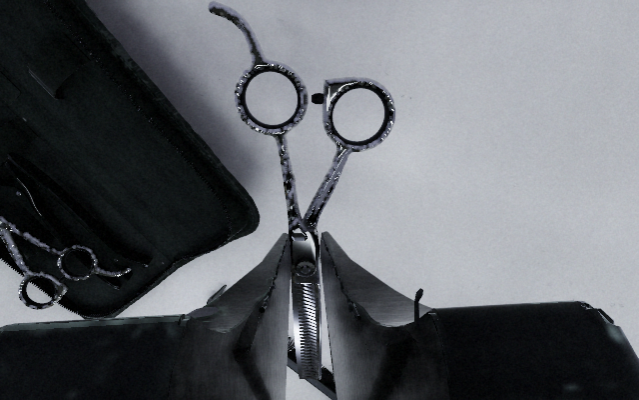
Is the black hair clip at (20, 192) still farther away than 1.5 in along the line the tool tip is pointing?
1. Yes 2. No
1.

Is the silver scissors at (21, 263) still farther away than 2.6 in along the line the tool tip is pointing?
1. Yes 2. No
2.

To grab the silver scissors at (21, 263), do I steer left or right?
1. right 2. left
2.

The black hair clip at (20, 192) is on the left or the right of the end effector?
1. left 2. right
1.

